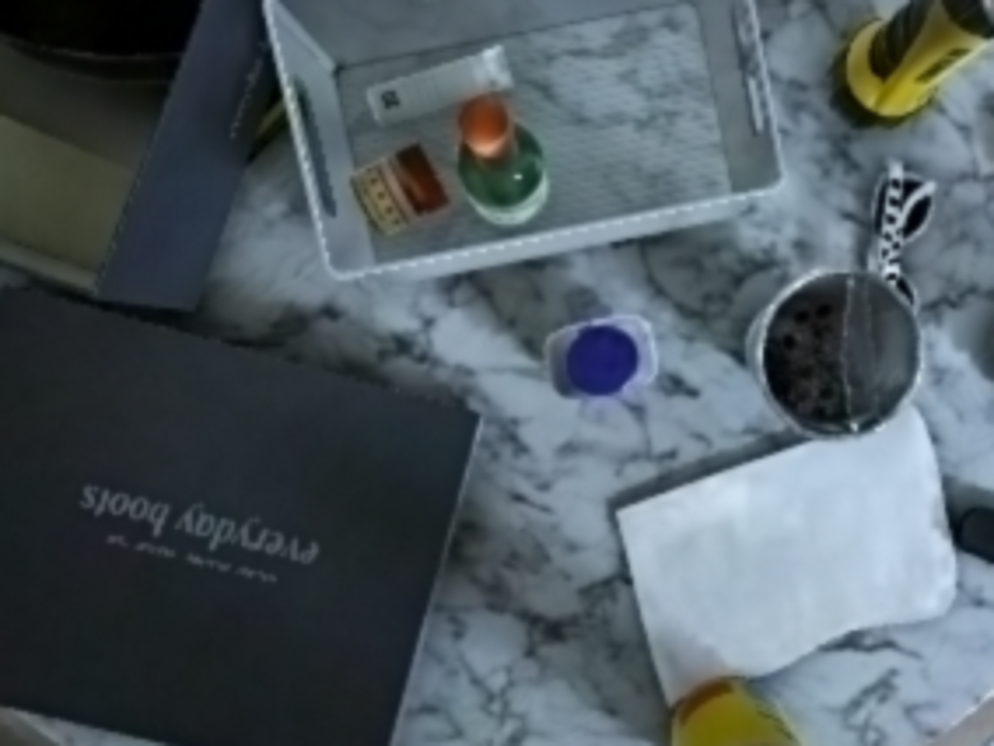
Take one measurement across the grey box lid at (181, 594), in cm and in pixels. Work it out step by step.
Real size ≈ 26.1 cm
Edge pixels: (146, 738), (243, 347)
Size in the image = √((243 − 146)² + (738 − 347)²) = 403 px
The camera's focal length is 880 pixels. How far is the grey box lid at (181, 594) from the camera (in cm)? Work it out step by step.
Distance = focal length × real size / size in the image = 880 × 26.1 / 403 = 57.0 cm
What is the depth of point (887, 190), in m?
0.591
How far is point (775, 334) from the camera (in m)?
0.528
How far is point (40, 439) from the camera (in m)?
0.550
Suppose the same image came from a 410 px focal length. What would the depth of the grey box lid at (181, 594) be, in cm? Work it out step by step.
Distance = focal length × real size / size in the image = 410 × 26.1 / 403 = 26.6 cm
